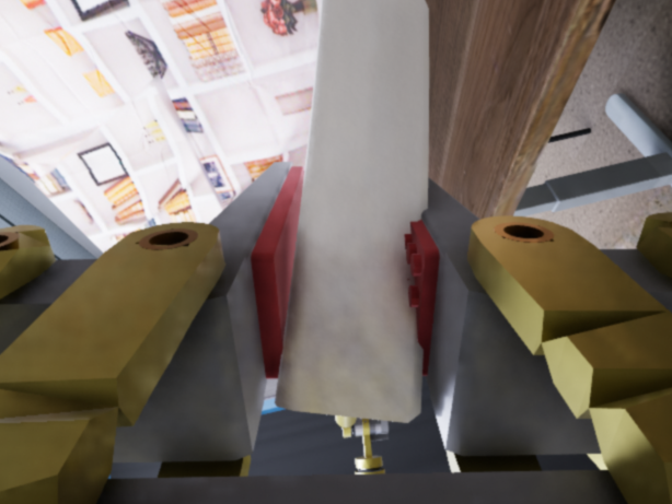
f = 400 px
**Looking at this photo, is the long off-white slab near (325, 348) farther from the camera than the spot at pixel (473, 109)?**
No

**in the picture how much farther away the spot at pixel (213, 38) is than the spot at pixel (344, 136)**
Roughly 32.6 inches

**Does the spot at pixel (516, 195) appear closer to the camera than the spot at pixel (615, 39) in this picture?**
Yes

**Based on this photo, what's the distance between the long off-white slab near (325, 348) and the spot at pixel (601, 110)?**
Roughly 65.8 inches

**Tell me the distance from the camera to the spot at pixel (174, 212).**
Roughly 50.1 inches

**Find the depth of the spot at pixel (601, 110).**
Roughly 54.4 inches

